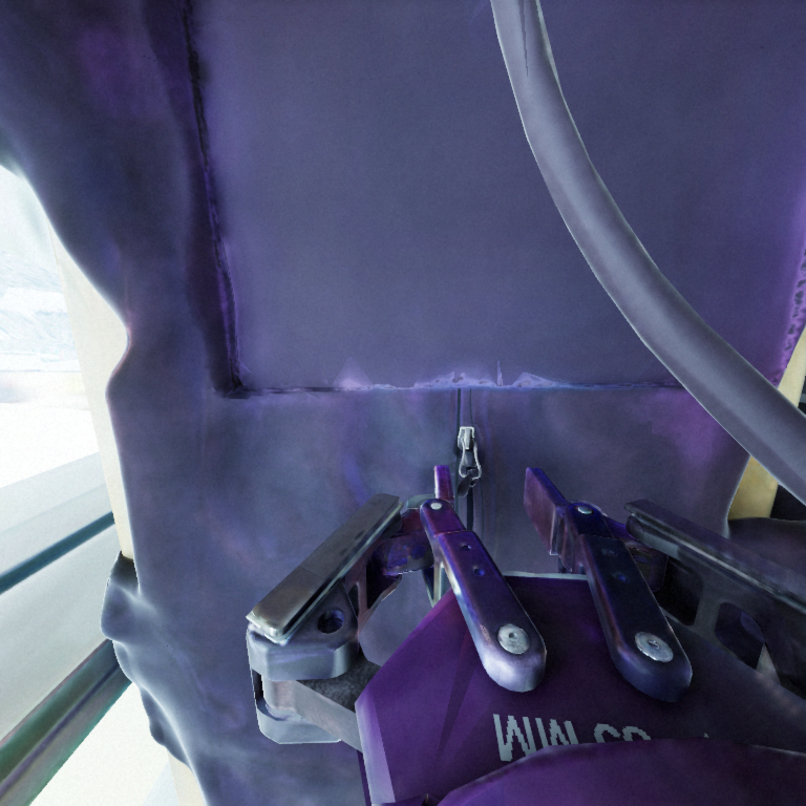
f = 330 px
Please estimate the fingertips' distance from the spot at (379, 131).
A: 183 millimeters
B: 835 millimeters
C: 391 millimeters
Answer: A
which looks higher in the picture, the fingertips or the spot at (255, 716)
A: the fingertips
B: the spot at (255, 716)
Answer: A
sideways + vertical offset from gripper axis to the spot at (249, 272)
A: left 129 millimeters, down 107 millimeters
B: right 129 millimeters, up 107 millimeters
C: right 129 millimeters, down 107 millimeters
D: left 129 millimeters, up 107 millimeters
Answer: D
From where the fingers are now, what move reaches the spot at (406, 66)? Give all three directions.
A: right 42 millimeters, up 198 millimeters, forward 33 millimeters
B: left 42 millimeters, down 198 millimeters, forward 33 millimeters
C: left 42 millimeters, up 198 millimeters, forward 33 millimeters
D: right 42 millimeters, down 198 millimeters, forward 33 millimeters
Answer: C
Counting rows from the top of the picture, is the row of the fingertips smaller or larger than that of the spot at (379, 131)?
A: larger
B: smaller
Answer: A
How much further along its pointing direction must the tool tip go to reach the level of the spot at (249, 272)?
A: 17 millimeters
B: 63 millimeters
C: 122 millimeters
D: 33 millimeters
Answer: D
